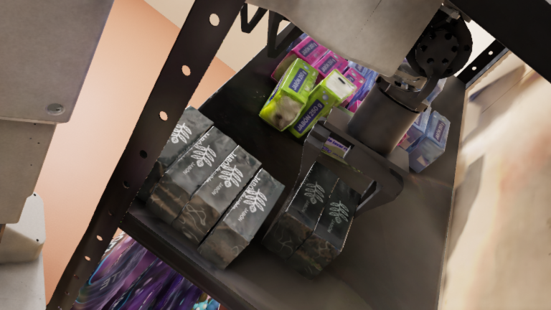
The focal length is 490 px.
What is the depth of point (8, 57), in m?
0.73
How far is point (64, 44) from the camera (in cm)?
74.4
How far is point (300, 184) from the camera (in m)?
0.55
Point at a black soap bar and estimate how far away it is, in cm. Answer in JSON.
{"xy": [238, 237], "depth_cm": 47.9}
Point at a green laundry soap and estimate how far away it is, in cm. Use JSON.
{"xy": [277, 109], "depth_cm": 69.4}
